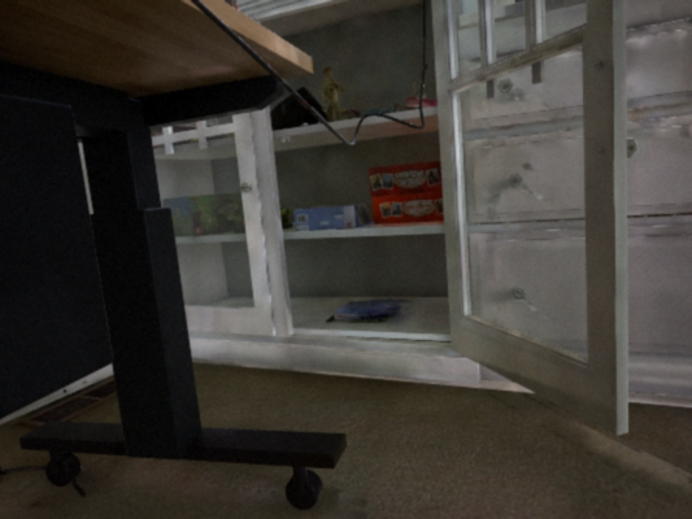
Q1. What's farther from the viewpoint: the blue box at (318,219) or the surface at (592,256)?
A1. The blue box at (318,219)

Q2. Which of the red box at (401,181) and the cupboard door at (526,310) is the camera farther from?
A2. The red box

Q3. Depth of the red boxes at (434,208) minus depth of the surface at (130,371) (meters)?
A3. Approximately 0.533 m

Q4. Which one is more in the foreground, the blue pouch at (360,312) or the surface at (248,86)?
A4. The surface at (248,86)

Q5. Next, the distance between the figurine at (327,96) and the cupboard door at (526,310). Use meters.
A5. Approximately 0.883 m

Q6. How far back is the figurine at (327,96) relative to the surface at (665,257), as seen by the camera (meters)?
A6. Approximately 0.471 m

